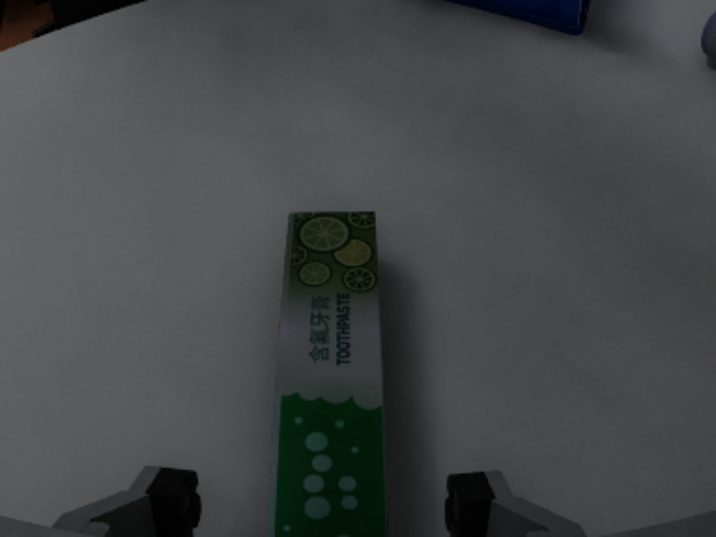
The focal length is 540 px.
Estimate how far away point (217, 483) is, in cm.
16.9
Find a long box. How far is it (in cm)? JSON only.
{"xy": [339, 356], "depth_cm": 17.3}
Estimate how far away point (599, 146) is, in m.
0.28
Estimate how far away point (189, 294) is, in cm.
22.1
